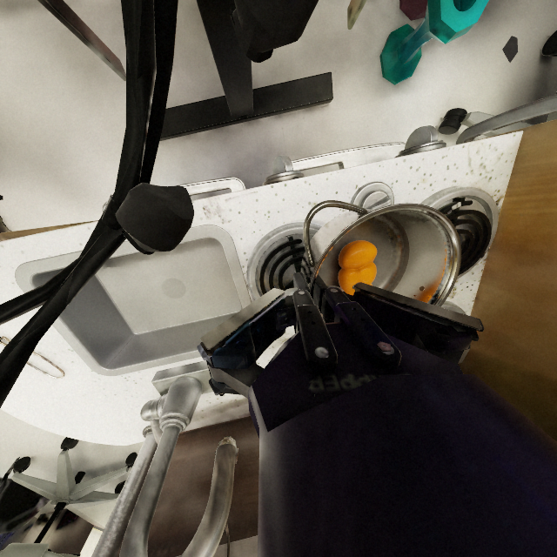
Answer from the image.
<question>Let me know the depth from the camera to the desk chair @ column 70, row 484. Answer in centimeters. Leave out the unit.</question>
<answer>110.2</answer>
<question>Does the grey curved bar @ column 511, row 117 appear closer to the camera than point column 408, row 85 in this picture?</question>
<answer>Yes.</answer>
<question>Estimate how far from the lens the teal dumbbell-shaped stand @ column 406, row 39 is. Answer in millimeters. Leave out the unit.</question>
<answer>547</answer>
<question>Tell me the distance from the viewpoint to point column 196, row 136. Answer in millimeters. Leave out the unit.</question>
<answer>628</answer>
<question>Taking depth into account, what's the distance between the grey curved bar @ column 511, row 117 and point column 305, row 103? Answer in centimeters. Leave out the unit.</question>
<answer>54.6</answer>
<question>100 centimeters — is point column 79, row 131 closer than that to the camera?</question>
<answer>Yes.</answer>
